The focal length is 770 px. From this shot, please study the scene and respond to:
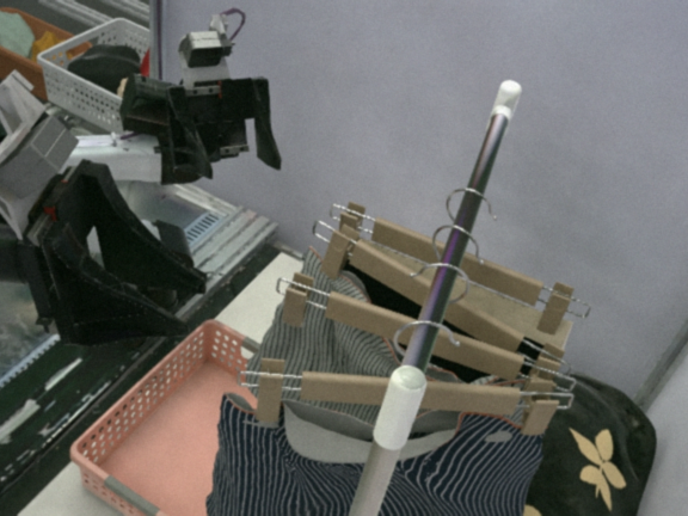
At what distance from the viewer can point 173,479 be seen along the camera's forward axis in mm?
1069

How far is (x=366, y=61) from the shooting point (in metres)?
1.213

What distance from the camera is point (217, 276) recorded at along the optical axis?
4.501 ft

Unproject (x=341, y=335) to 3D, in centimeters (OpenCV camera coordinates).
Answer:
(-0.3, 8.1, 80.9)

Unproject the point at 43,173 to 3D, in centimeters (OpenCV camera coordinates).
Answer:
(-18.3, -5.1, 47.4)

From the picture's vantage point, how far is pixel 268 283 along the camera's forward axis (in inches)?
54.29

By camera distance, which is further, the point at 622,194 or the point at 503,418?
the point at 622,194

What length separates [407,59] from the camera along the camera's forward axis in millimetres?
1173

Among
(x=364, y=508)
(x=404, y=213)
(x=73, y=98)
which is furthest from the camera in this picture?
(x=73, y=98)

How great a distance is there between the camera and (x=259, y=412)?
66.1 centimetres

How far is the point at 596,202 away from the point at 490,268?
0.438 meters

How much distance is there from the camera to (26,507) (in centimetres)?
101.2

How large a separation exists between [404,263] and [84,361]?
0.605m

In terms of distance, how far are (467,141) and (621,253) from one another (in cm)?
29.3

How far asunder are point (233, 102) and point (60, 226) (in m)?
0.507

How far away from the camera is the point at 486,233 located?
1.274m

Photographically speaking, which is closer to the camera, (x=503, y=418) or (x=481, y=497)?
(x=503, y=418)
